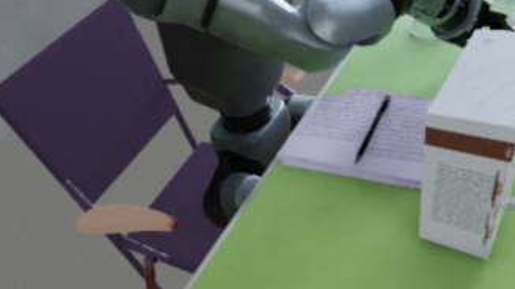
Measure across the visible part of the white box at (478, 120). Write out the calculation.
Real span ~ 21.9 cm
Edges: (441, 244), (505, 31)
Apparent span = sqrt((505 - 441)**2 + (244 - 31)**2) = 222 px
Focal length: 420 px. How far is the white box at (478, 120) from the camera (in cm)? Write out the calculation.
Depth = focal length * real span / apparent span = 420 * 21.9 / 222 = 41.4 cm
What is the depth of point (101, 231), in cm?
78.0
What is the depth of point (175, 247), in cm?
102.8
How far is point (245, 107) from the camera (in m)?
0.626
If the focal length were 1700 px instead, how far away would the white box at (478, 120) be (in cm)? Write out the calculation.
Depth = focal length * real span / apparent span = 1700 * 21.9 / 222 = 167.7 cm
